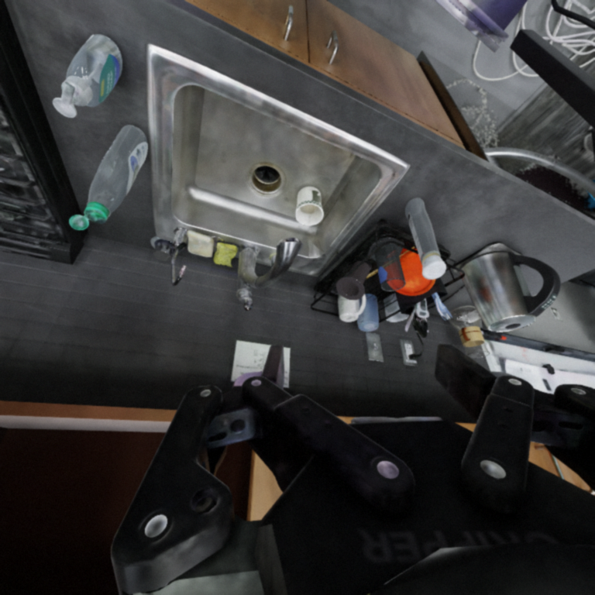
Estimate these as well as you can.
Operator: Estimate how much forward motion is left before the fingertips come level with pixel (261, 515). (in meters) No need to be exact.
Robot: Looks like 0.16 meters.
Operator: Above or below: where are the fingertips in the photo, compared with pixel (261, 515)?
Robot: In the photo, the fingertips are above pixel (261, 515).
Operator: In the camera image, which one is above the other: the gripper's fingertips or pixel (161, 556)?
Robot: The gripper's fingertips appear above pixel (161, 556) in the camera image.
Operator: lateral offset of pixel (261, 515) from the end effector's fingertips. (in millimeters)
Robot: Roughly 94 millimeters to the left.
